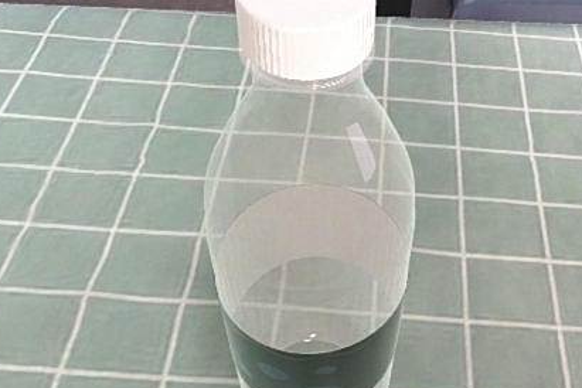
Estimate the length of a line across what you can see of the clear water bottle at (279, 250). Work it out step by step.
True span ~ 5.6 cm
Edge pixels: (209, 251), (410, 249)
Apparent span = sqrt((410 - 209)**2 + (251 - 249)**2) = 201 px
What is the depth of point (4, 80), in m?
0.424
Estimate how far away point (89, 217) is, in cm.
35.6
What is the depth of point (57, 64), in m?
0.438
